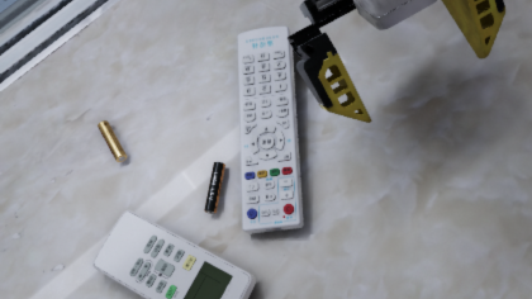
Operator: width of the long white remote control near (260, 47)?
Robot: 5.0 cm
